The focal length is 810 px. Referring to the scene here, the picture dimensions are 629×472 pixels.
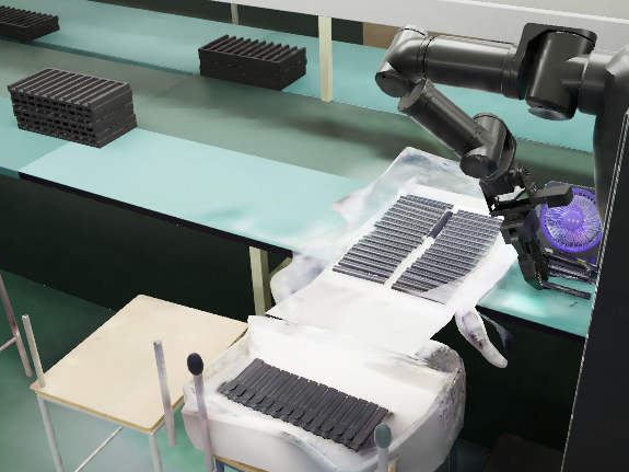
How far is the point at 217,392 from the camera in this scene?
1720 millimetres

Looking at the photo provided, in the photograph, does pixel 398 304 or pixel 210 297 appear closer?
pixel 398 304

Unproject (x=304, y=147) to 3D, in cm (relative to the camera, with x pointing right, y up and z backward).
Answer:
(-2.9, 26.1, -239.9)

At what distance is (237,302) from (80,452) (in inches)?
32.52

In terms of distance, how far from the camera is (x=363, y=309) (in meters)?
1.776

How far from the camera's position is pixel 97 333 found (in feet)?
6.770

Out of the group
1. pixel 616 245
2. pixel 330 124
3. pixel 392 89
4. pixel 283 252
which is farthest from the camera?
pixel 330 124

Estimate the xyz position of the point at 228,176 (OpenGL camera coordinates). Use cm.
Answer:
(-23.9, 16.3, -225.5)

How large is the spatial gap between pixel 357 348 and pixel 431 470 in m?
0.318

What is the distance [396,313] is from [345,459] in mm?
344

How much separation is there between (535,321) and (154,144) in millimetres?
1302

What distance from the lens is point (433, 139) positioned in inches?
95.00

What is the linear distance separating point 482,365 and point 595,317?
1.449 metres

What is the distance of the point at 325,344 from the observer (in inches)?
72.33

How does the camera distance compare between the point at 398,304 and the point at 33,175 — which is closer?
the point at 398,304

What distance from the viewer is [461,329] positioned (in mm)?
1709

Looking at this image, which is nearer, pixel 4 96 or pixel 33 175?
pixel 33 175

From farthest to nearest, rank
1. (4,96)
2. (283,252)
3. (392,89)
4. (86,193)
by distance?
1. (4,96)
2. (86,193)
3. (283,252)
4. (392,89)

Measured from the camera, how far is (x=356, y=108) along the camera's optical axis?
8.614 feet

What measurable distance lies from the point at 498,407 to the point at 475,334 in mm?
888

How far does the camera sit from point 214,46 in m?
2.871

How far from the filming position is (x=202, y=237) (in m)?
3.399

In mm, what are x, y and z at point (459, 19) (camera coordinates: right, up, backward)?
(338, 503, -1891)
